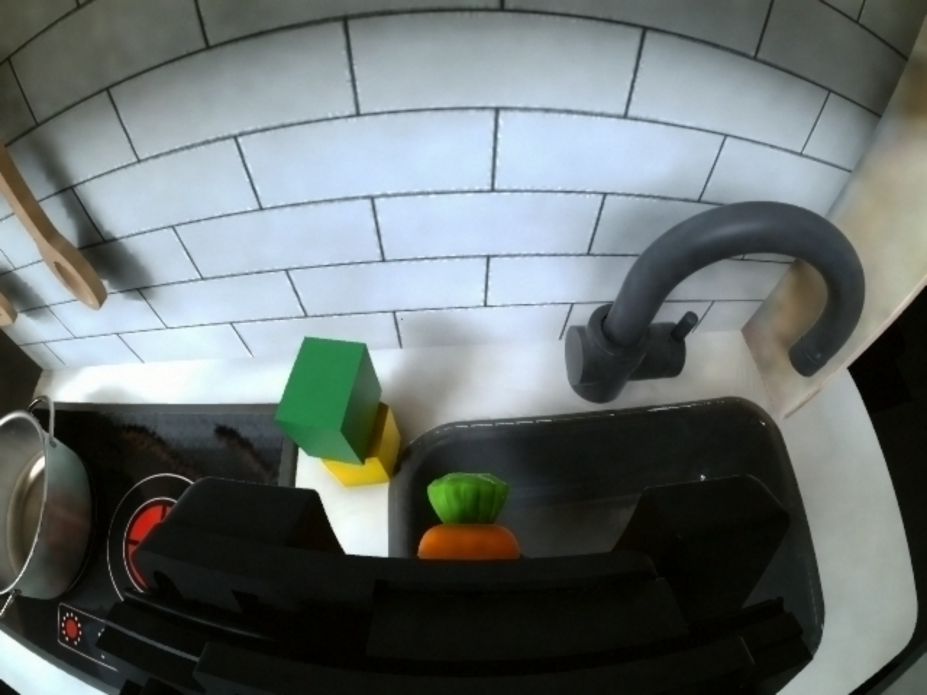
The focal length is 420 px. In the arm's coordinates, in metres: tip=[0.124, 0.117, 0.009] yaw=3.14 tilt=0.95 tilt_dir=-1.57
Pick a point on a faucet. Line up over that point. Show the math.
Faucet: pixel (603, 361)
Going straight down, the gripper lands at: (466, 565)
Error right in the picture ≈ 0.067 m
Error up in the picture ≈ 0.093 m
Picture right, in the arm's axes = (cos(yaw), sin(yaw)) = (cos(3.14), sin(3.14)) = (-1.000, 0.002)
Picture up, in the arm's axes = (-sin(yaw), cos(yaw)) = (-0.002, -1.000)
Move = error right × picture right + error up × picture up = 0.067 × (-1.000, 0.002) + 0.093 × (-0.002, -1.000) = (-0.067, -0.093) m
Target = tip + move = (0.124, 0.117) + (-0.067, -0.093) = (0.057, 0.024) m
Length of the move = √((-0.067)² + (-0.093)²) = 0.115 m
Lined up before moving (within 0.02 m)? 0.115 ≥ 0.02, so no
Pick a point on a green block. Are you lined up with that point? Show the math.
Green block: pixel (351, 391)
Going straight down, the gripper lands at: (466, 565)
Error right in the picture ≈ -0.042 m
Error up in the picture ≈ 0.056 m
Picture right, in the arm's axes = (cos(yaw), sin(yaw)) = (cos(3.14), sin(3.14)) = (-1.000, 0.002)
Picture up, in the arm's axes = (-sin(yaw), cos(yaw)) = (-0.002, -1.000)
Move = error right × picture right + error up × picture up = -0.042 × (-1.000, 0.002) + 0.056 × (-0.002, -1.000) = (0.042, -0.056) m
Target = tip + move = (0.124, 0.117) + (0.042, -0.056) = (0.166, 0.061) m
Length of the move = √(0.042² + (-0.056)²) = 0.070 m
Lined up (within 0.02 m)? 0.070 ≥ 0.02, so no
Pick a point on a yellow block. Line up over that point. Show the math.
Yellow block: pixel (352, 475)
Going straight down, the gripper lands at: (466, 565)
Error right in the picture ≈ -0.054 m
Error up in the picture ≈ 0.042 m
Picture right, in the arm's axes = (cos(yaw), sin(yaw)) = (cos(3.14), sin(3.14)) = (-1.000, 0.002)
Picture up, in the arm's axes = (-sin(yaw), cos(yaw)) = (-0.002, -1.000)
Move = error right × picture right + error up × picture up = -0.054 × (-1.000, 0.002) + 0.042 × (-0.002, -1.000) = (0.054, -0.042) m
Target = tip + move = (0.124, 0.117) + (0.054, -0.042) = (0.178, 0.075) m
Length of the move = √(0.054² + (-0.042)²) = 0.068 m
Lined up before moving (within 0.02 m)? 0.068 ≥ 0.02, so no
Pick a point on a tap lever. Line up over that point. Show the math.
Tap lever: pixel (677, 338)
Going straight down, the gripper lands at: (466, 565)
Error right in the picture ≈ 0.112 m
Error up in the picture ≈ 0.104 m
Picture right, in the arm's axes = (cos(yaw), sin(yaw)) = (cos(3.14), sin(3.14)) = (-1.000, 0.002)
Picture up, in the arm's axes = (-sin(yaw), cos(yaw)) = (-0.002, -1.000)
Move = error right × picture right + error up × picture up = 0.112 × (-1.000, 0.002) + 0.104 × (-0.002, -1.000) = (-0.112, -0.104) m
Target = tip + move = (0.124, 0.117) + (-0.112, -0.104) = (0.012, 0.013) m
Length of the move = √((-0.112)² + (-0.104)²) = 0.153 m
Lined up before moving (within 0.02 m)? 0.153 ≥ 0.02, so no
